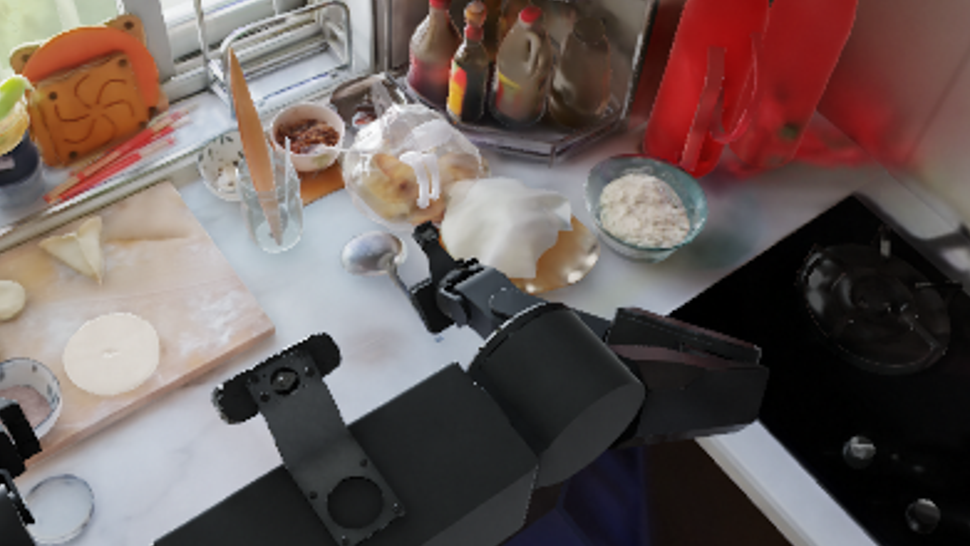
The breadth of the trivet at pixel (x=93, y=107) is about 0.13 m.
The pale dough wrapper at pixel (x=135, y=351) is roughly 0.12 m across.
